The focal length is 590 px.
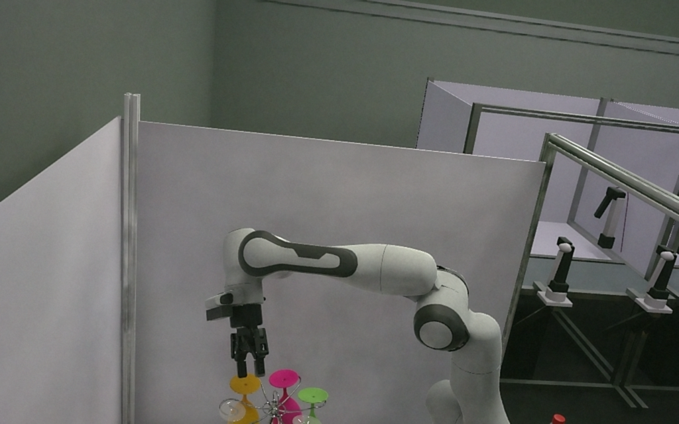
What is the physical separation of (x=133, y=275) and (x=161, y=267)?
0.071 metres

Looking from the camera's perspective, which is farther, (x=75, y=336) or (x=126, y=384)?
(x=126, y=384)

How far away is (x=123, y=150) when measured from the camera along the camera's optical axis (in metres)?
1.418

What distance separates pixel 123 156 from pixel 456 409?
1.003 m

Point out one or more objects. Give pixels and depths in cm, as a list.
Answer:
- pink wine glass (284, 379): 149.4 cm
- wine glass rack (276, 410): 139.5 cm
- green wine glass (308, 395): 144.6 cm

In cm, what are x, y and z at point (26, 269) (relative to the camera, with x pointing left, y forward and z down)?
(48.7, 91.0, 8.9)

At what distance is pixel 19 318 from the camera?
901 millimetres

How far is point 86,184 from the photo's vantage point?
3.856 ft

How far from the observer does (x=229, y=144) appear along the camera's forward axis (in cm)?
143.5

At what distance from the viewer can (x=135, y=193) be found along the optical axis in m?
1.444

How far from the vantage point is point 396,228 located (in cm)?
155.3

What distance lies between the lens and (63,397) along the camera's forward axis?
1146 millimetres

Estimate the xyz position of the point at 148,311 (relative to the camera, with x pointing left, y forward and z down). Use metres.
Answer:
(0.513, 1.574, 0.267)

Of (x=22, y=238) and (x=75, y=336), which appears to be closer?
(x=22, y=238)

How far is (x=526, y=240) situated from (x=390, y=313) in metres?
0.425

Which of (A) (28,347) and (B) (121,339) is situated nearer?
(A) (28,347)

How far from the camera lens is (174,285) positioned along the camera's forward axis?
5.099 feet

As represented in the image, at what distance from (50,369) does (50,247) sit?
23.0cm
